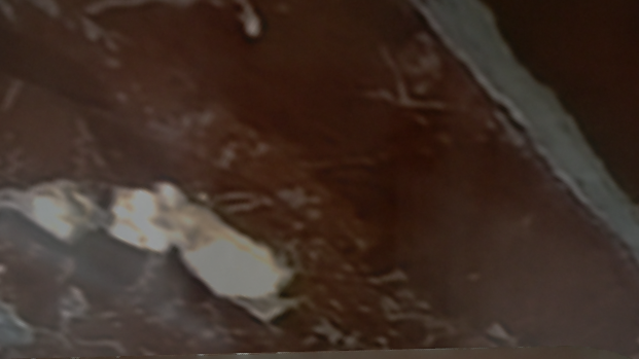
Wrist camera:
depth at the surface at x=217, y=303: 137 mm
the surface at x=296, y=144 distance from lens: 127 mm
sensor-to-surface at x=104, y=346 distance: 140 mm
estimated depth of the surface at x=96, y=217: 132 mm
